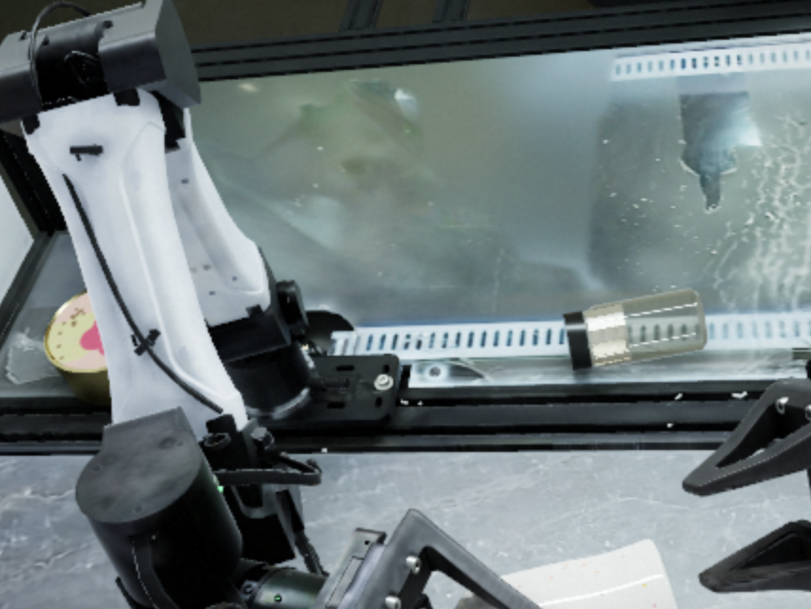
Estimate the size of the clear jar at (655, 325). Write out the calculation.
True span ≈ 6.0 cm
Edge pixels: (627, 331), (705, 317)
Span in pixels = √((705 - 627)² + (331 - 317)²) = 79 px
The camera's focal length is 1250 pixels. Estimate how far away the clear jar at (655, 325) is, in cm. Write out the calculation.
Distance = focal length × true span / span in pixels = 1250 × 6.0 / 79 = 94.9 cm
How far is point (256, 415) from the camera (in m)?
0.99
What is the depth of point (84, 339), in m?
1.06
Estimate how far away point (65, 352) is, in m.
1.06
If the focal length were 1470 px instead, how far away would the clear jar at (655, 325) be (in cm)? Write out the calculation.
Distance = focal length × true span / span in pixels = 1470 × 6.0 / 79 = 111.6 cm
